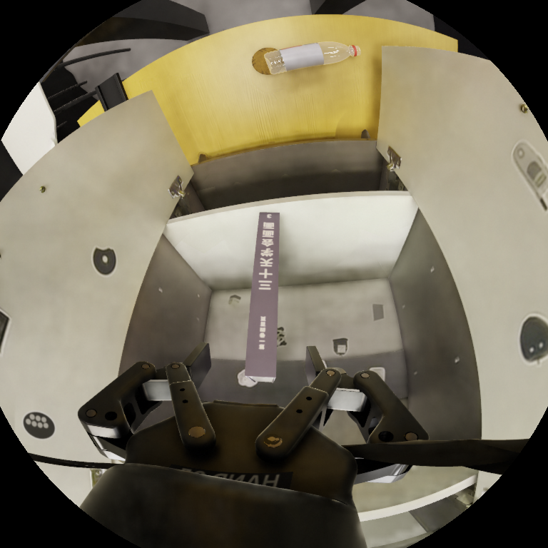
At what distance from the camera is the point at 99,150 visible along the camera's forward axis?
7.66 inches

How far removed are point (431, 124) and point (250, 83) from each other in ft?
1.431

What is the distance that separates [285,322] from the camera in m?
0.517

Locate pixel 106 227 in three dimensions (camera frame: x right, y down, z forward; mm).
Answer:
(-241, -67, 229)

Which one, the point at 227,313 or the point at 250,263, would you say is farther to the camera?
the point at 227,313

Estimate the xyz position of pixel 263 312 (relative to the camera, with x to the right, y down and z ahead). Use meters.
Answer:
(-0.013, 0.047, 0.255)

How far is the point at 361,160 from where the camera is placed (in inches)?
17.04

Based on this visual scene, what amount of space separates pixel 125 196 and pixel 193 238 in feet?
0.565

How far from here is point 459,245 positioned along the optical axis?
0.601 feet

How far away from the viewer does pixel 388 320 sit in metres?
0.461

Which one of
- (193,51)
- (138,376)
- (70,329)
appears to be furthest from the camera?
(193,51)

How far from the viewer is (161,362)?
351 mm

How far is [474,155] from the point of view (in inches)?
4.81

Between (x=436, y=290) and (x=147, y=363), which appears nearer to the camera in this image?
(x=147, y=363)

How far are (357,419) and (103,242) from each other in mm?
338

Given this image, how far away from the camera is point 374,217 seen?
1.137ft

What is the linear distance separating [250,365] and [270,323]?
2.21 inches
